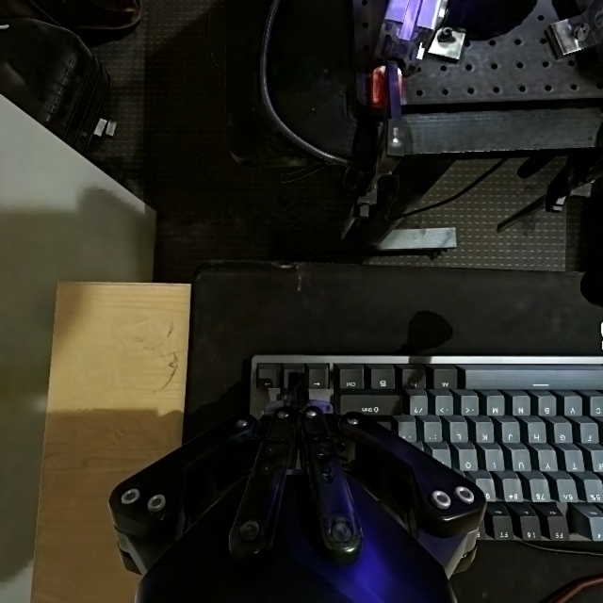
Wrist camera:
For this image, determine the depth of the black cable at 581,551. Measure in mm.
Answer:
229mm from the camera.
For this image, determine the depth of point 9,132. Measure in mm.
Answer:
541mm from the camera.
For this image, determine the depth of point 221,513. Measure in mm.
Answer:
91mm from the camera.
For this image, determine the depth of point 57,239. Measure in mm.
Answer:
647mm from the camera.
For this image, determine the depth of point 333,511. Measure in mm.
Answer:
85mm from the camera.
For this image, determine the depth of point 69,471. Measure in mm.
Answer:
248mm from the camera.
